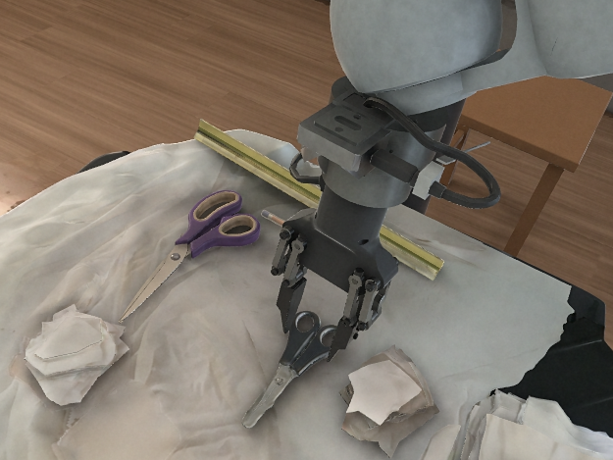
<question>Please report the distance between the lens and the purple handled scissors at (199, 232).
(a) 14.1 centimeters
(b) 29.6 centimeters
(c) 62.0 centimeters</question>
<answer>c</answer>
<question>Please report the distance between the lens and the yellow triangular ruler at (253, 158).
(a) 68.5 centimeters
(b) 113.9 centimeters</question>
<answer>a</answer>
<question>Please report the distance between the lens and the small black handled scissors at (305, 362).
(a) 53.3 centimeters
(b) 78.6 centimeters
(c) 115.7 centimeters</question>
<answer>a</answer>
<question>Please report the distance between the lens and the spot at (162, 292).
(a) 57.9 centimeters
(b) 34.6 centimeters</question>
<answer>a</answer>
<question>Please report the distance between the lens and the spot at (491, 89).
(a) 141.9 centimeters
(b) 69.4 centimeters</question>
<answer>a</answer>
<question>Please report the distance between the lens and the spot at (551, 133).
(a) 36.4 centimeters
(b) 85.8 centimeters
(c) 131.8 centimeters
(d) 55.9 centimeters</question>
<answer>c</answer>
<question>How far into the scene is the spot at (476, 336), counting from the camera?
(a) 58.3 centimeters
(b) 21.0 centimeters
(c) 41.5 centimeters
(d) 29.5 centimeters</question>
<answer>a</answer>
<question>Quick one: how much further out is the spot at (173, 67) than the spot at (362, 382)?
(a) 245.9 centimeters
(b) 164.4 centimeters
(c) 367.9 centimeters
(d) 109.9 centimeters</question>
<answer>b</answer>
